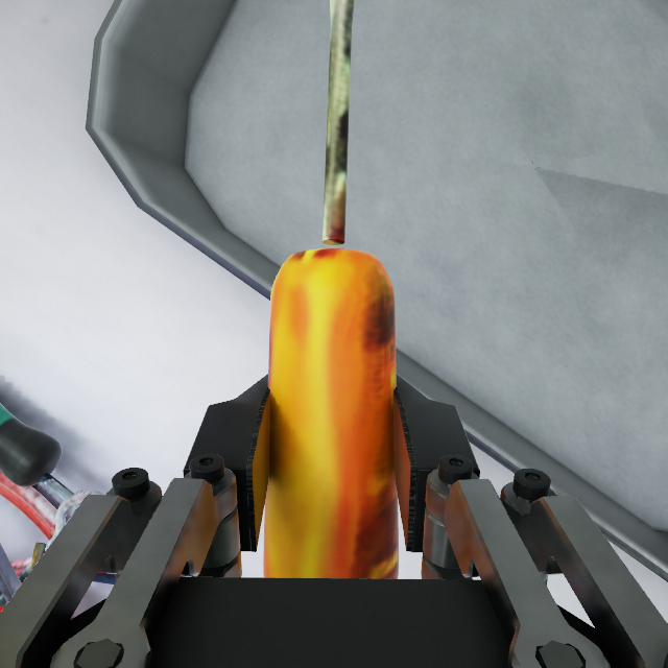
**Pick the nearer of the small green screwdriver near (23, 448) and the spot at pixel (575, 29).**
small green screwdriver near (23, 448)

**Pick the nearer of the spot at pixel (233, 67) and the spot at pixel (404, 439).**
spot at pixel (404, 439)

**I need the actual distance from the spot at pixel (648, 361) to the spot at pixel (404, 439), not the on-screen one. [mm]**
195

